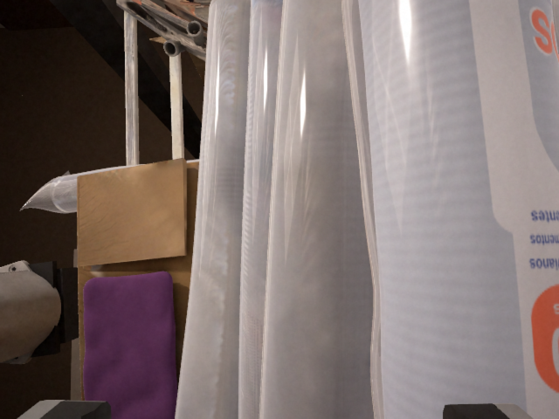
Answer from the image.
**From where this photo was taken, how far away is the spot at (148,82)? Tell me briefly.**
54.8 inches.

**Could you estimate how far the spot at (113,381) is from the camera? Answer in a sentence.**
Its depth is about 12.9 inches.

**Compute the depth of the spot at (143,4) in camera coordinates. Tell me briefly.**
Around 26.5 inches.

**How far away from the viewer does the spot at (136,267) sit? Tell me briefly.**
Roughly 14.2 inches from the viewpoint.

